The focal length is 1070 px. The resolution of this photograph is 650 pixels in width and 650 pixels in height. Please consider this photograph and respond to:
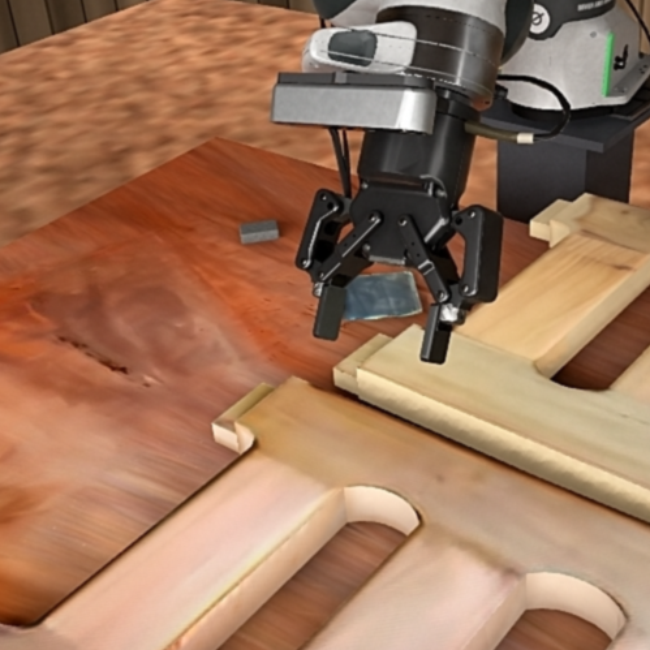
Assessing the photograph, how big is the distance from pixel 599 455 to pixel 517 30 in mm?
324

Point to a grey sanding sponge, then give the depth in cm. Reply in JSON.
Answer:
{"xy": [271, 227], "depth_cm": 117.4}

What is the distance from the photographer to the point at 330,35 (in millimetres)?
686

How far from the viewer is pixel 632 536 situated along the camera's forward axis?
2.321ft

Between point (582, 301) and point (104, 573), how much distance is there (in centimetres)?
48.7

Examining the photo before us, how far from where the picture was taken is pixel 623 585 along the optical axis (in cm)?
67.2

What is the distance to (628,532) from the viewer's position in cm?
71.1

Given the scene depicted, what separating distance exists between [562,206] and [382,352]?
341 mm

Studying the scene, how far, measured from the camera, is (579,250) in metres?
1.034

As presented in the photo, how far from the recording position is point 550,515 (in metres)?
0.731

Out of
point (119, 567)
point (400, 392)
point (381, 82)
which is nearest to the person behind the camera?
point (381, 82)

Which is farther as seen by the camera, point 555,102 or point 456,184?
point 555,102

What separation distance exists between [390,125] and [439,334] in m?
0.143

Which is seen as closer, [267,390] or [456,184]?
[456,184]

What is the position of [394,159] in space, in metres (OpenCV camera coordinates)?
(0.045, -0.107, 0.692)

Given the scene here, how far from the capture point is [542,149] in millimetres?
1393

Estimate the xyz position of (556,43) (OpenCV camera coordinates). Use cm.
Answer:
(27.6, -33.5, 127.5)

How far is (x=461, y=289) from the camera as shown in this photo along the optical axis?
0.674 m
